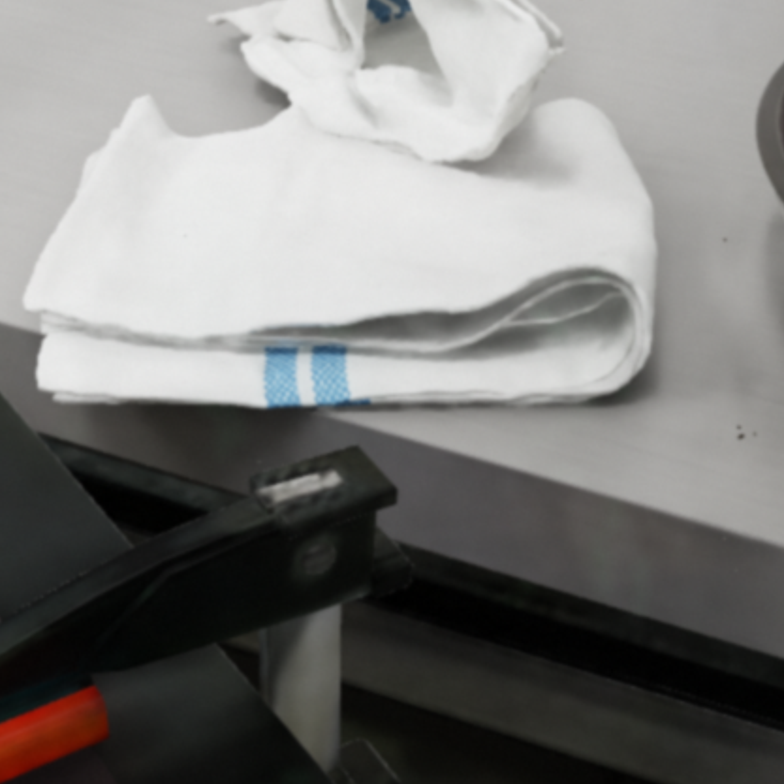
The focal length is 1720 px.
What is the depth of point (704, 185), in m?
0.637
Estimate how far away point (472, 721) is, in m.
0.601
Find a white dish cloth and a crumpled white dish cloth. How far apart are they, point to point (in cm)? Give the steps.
White dish cloth: at (217, 239), depth ≈ 54.2 cm
Crumpled white dish cloth: at (346, 36), depth ≈ 66.5 cm
Difference across the image ≈ 9.0 cm
Depth difference = 66.5 - 54.2 = 12.3 cm
Total distance = √(difference across the image² + depth difference²) = √(9.0² + 12.3²) = 15.2 cm
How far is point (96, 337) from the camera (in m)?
0.506
